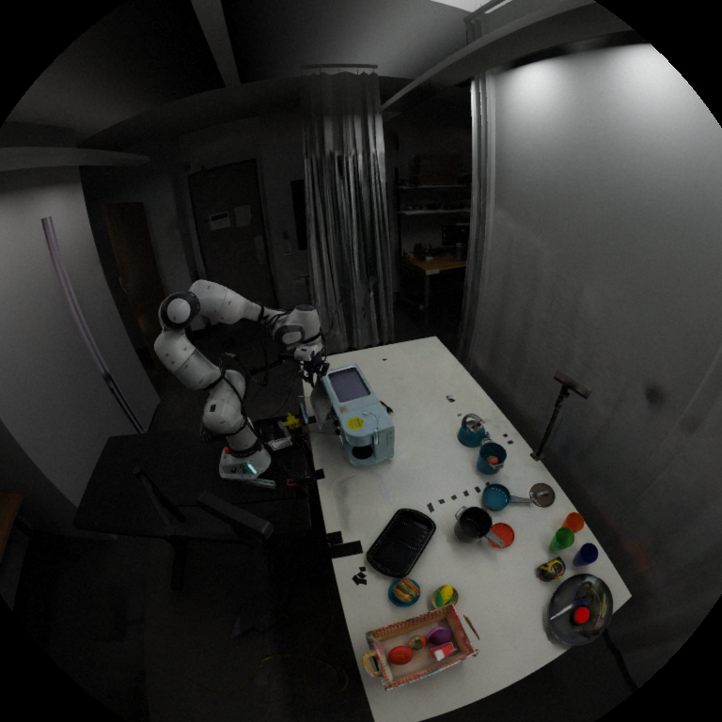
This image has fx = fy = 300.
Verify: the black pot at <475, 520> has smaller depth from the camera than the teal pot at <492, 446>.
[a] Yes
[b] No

a

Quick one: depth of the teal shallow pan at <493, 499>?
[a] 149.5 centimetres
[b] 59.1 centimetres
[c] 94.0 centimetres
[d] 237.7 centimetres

c

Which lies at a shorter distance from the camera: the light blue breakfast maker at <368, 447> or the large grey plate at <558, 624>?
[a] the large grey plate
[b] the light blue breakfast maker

a

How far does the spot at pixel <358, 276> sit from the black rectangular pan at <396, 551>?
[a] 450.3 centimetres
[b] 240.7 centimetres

b

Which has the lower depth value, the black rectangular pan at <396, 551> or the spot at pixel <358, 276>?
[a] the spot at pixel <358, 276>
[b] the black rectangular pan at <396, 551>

b

